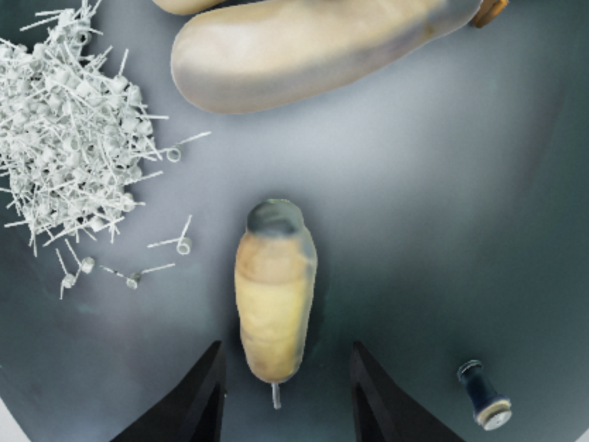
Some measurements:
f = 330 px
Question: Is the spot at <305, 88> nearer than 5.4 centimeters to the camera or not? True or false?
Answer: False

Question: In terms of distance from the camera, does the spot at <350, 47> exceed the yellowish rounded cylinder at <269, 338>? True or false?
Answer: False

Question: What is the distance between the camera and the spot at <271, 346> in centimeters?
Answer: 9.9

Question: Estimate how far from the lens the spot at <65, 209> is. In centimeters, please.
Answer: 9.6

